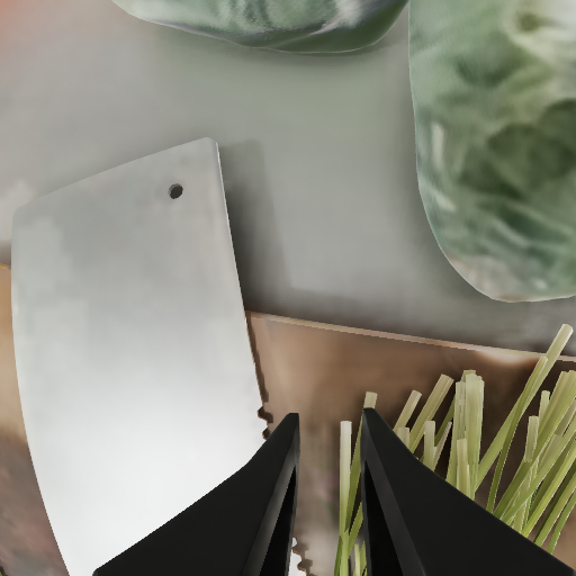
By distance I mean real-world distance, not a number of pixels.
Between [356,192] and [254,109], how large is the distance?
60 millimetres

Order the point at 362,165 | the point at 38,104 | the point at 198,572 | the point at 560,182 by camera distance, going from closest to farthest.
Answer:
the point at 198,572, the point at 560,182, the point at 362,165, the point at 38,104

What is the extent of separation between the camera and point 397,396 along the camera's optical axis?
0.397ft

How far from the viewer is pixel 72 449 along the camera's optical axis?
4.97 inches

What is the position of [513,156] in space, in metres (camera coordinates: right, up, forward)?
(0.059, 0.035, 0.090)

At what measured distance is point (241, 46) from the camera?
17.2 cm

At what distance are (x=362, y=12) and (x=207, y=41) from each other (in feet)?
0.291

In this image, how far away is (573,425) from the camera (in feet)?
0.316

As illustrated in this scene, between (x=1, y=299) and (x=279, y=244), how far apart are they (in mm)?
122

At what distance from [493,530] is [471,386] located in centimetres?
7.1

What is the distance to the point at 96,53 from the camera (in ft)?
0.601

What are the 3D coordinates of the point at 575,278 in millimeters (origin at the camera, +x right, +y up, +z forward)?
(93, 3, 107)

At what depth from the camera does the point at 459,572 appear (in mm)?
37

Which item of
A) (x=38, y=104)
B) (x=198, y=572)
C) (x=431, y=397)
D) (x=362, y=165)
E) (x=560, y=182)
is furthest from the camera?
(x=38, y=104)

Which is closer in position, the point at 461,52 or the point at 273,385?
the point at 461,52

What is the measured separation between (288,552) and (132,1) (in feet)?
0.695

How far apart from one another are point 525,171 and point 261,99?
0.396ft

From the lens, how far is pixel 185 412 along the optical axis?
0.124 metres

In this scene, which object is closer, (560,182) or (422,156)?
(560,182)

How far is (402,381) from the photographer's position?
0.398 feet

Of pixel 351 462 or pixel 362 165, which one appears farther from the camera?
pixel 362 165

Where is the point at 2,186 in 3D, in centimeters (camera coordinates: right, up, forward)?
(-15.9, 5.5, 17.9)

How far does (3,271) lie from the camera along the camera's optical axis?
0.142 m
